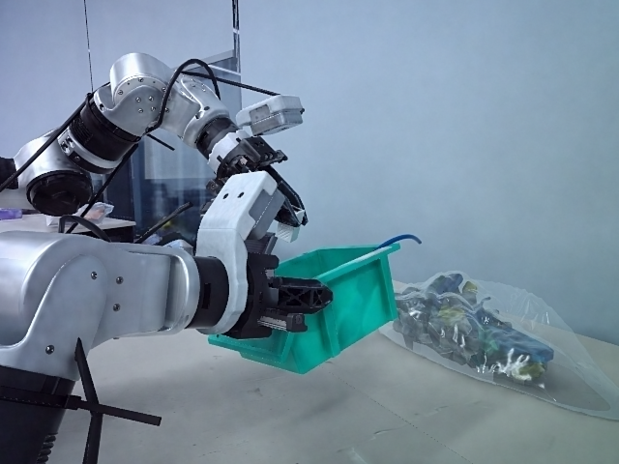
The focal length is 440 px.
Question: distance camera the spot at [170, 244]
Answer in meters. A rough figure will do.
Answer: 2.1

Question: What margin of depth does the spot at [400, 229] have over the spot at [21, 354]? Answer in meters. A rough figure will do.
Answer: 1.1

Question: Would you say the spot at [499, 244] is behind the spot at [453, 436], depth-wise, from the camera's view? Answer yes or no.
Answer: Yes.

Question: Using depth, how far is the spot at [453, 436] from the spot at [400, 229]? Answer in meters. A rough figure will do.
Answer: 0.8

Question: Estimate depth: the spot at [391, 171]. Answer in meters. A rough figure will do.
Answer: 1.2

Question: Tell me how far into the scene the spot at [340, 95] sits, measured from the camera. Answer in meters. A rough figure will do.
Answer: 1.4

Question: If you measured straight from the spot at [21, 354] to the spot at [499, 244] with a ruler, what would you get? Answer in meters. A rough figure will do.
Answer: 1.0

